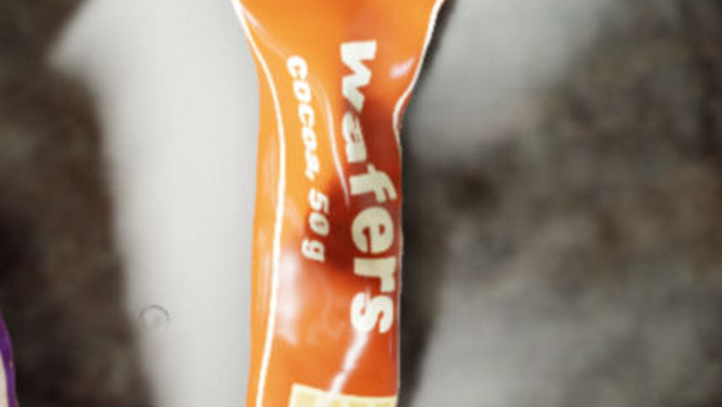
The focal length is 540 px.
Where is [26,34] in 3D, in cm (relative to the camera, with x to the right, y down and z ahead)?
(-8.2, -4.1, 12.7)

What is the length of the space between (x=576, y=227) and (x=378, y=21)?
82 mm

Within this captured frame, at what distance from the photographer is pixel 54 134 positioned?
133 mm

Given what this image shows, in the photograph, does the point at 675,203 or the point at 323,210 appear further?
the point at 675,203

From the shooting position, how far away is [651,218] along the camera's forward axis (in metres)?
0.16

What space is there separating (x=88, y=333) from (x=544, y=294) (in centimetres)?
13.2

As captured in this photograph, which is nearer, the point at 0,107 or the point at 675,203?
the point at 0,107

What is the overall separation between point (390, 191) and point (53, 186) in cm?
8.8

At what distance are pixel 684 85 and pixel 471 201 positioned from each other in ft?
0.21

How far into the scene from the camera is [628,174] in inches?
6.23

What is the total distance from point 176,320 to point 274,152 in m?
0.06

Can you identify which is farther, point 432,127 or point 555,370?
point 555,370

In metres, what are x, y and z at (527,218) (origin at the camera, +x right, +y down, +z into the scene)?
(0.046, 0.005, 0.157)

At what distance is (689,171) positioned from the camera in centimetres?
16.1

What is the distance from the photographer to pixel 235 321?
0.15 meters

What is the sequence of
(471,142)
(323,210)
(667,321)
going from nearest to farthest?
(323,210)
(471,142)
(667,321)

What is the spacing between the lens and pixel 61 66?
130 mm

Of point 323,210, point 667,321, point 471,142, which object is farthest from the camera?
point 667,321

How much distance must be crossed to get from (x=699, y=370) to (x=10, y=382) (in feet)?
0.64

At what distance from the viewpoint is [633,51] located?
151 millimetres

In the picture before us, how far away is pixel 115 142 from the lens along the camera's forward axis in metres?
0.14

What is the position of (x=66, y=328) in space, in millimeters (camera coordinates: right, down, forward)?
(-83, 35, 144)

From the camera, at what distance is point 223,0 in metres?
0.13
